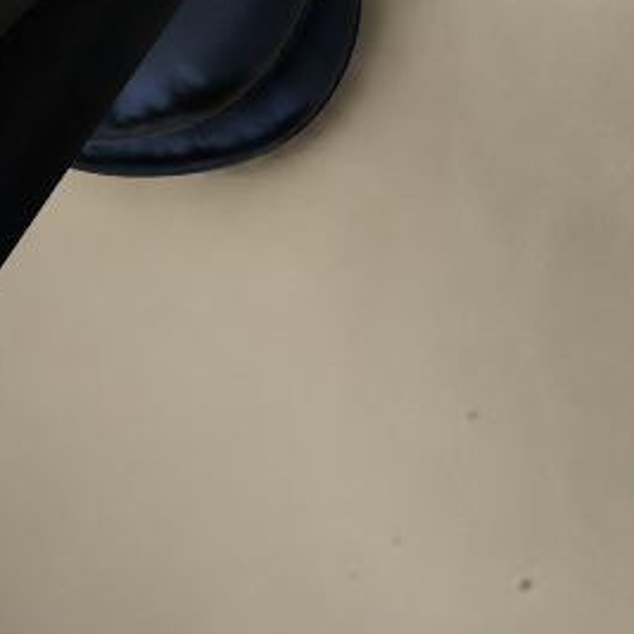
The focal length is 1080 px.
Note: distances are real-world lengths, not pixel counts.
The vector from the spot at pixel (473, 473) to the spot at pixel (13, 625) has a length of 126 millimeters.
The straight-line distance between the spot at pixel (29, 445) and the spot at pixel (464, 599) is 113 millimeters.
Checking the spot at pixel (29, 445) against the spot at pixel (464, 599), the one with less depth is the spot at pixel (464, 599).
